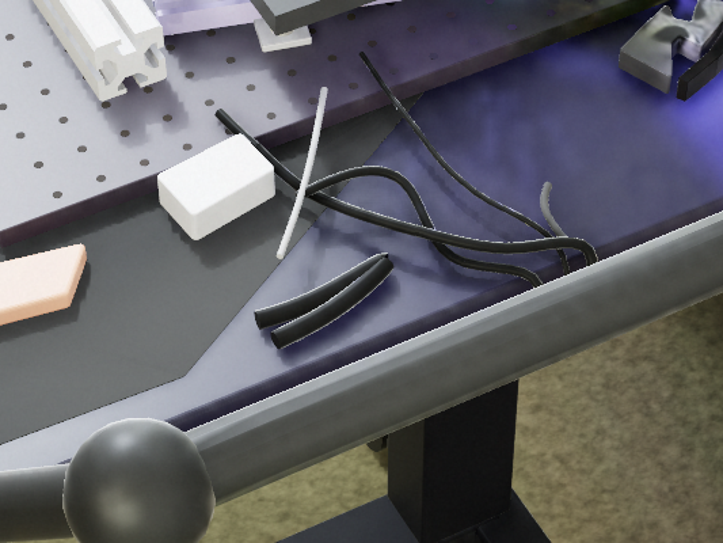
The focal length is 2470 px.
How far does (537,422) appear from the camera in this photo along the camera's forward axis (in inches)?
84.31

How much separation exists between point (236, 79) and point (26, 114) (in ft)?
0.380

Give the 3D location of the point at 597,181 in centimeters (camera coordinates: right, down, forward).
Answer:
(12.6, -4.8, 131.6)

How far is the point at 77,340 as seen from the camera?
1.242 metres

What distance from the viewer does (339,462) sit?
6.935ft

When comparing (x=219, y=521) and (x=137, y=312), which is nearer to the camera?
(x=137, y=312)

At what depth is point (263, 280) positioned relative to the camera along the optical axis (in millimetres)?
1268

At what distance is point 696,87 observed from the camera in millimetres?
1357

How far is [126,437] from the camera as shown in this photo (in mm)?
879

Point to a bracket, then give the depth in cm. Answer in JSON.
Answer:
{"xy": [706, 34], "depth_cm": 137.2}

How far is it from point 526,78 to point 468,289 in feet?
0.530

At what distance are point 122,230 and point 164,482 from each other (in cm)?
43.6

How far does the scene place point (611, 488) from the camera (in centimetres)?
209.3

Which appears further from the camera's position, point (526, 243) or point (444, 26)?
point (444, 26)

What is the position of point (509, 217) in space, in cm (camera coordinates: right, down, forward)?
(7.8, -2.8, 129.8)

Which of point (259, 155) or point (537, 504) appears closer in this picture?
point (259, 155)

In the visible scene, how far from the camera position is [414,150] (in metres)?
1.333

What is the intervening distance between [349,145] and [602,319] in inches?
16.28
